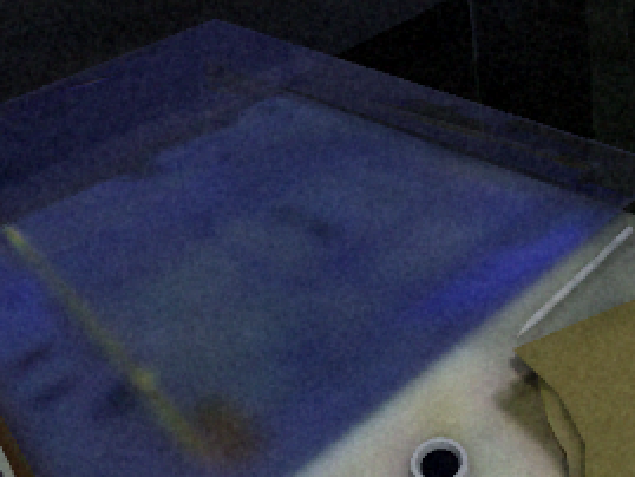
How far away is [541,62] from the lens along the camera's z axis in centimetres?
78.9

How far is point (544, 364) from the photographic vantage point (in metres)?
0.467

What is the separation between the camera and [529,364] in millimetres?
469

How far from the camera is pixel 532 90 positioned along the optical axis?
0.811 m

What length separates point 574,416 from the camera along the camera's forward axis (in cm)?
43.4
